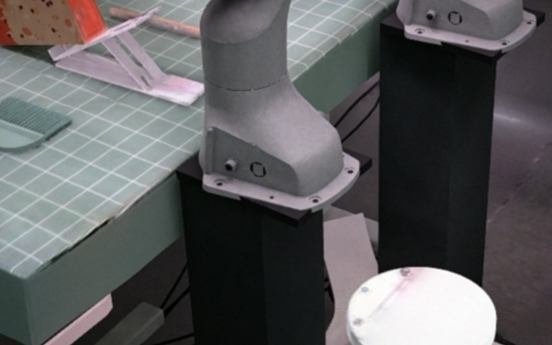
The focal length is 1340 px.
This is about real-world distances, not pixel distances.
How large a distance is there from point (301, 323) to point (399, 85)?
18.15 inches

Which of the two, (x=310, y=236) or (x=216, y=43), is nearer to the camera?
(x=216, y=43)

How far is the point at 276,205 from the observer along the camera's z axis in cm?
172.3

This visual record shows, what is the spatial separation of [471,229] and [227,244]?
66.7 centimetres

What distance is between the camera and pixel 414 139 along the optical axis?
2.22 meters

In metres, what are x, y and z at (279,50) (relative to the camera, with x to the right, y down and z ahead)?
(0.004, -0.155, 1.698)

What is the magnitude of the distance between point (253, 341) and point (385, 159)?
1.674ft

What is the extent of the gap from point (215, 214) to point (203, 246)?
0.07 metres

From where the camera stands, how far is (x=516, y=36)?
206.6 cm

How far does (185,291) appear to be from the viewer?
2.73 metres

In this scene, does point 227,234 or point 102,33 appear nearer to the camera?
point 227,234

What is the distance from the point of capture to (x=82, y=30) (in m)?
2.00

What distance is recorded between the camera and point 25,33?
2.08 metres

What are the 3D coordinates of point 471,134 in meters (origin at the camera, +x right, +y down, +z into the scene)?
(0.326, -0.063, 2.229)

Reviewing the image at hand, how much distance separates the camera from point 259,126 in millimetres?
1716

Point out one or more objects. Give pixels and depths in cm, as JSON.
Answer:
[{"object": "wooden stick", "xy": [171, 25], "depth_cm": 214.0}, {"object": "green hand brush", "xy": [14, 125], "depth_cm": 191.0}]

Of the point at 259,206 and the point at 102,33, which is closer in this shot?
the point at 259,206

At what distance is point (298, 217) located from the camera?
5.582ft
